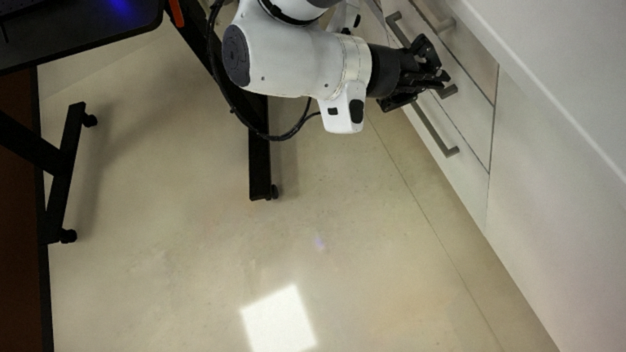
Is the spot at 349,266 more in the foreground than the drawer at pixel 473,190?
Nope
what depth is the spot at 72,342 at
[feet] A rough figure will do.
5
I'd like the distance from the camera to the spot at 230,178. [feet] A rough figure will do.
5
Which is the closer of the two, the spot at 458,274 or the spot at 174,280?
spot at 458,274
